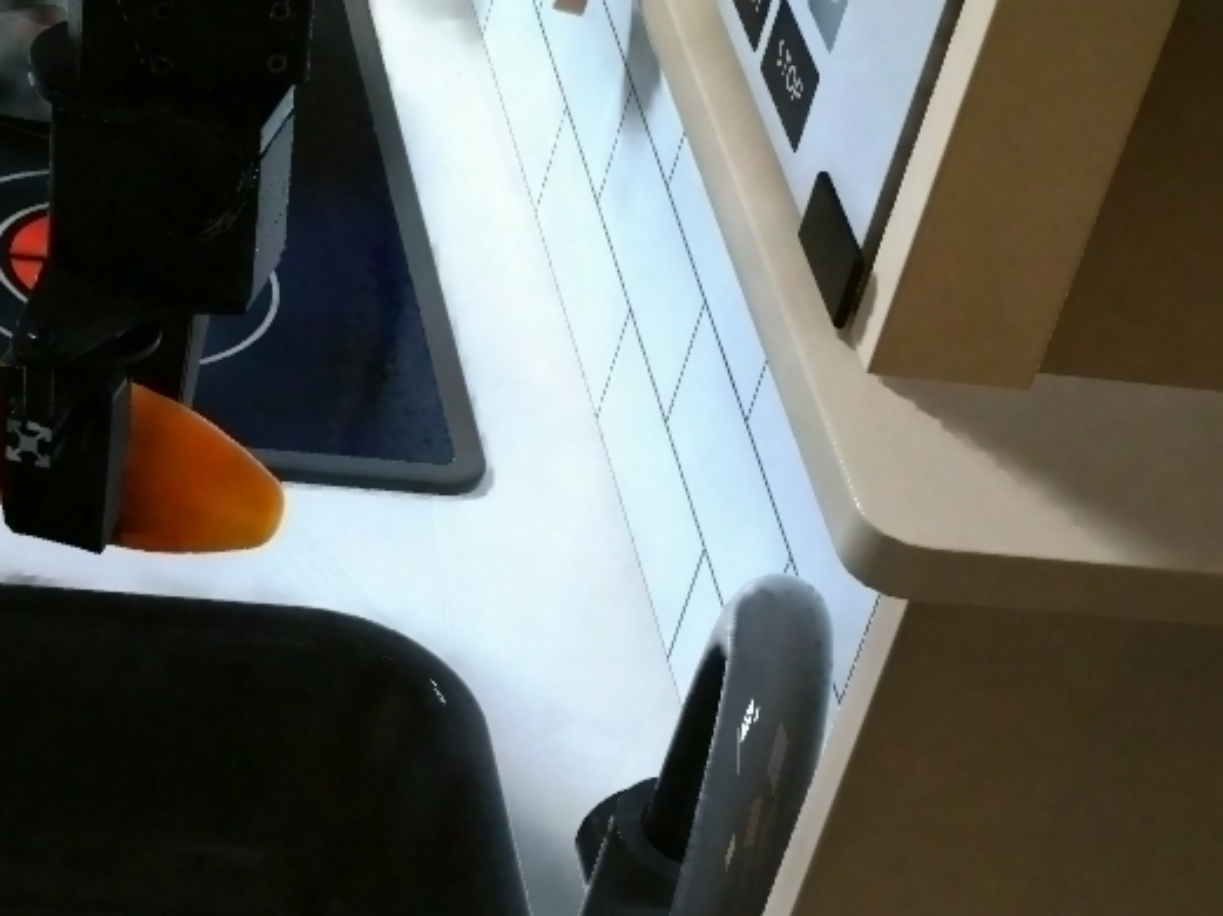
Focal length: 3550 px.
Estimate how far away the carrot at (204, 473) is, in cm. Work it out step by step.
Actual size ≈ 3.0 cm
Edge pixels: (192, 553), (212, 423)
Size in pixels = √((212 − 192)² + (553 − 423)²) = 132 px
Depth = focal length × actual size ÷ size in pixels = 3550 × 3.0 ÷ 132 = 80.7 cm
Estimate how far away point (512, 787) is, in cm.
81.2
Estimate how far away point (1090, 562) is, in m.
0.464
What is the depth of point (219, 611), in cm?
82.8
